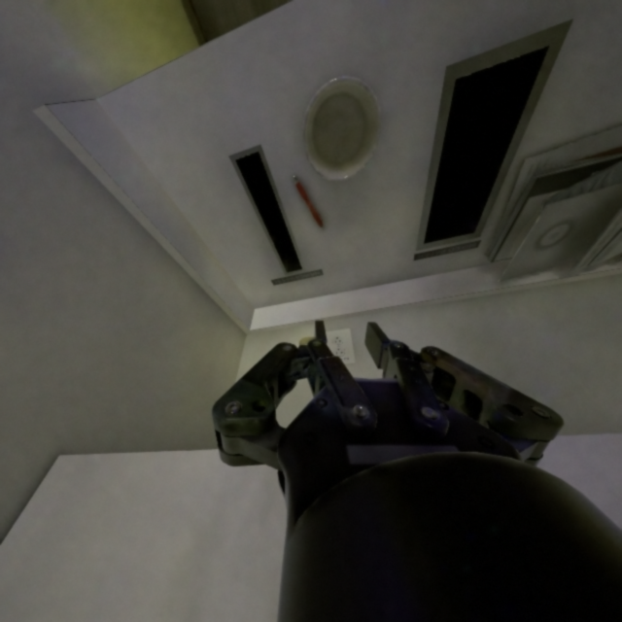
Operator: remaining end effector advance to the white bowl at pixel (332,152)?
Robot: 12.4 inches
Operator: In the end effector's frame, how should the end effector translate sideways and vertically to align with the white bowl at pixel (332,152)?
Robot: 0.7 inches to the right and 9.2 inches up
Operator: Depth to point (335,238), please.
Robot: 21.2 inches
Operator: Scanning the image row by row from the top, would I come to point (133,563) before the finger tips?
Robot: no
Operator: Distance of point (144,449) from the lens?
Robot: 13.2 inches
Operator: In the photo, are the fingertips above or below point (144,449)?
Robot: above
